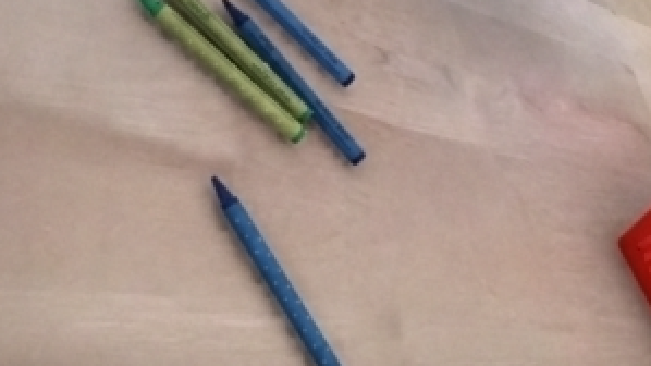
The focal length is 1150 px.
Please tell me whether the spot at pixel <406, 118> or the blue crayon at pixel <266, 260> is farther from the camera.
the spot at pixel <406, 118>
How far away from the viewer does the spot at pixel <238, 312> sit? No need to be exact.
42 cm
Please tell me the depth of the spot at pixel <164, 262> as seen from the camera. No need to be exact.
41 cm
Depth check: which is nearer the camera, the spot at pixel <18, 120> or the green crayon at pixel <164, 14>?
the spot at pixel <18, 120>
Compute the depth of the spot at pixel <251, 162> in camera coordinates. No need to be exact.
47 cm
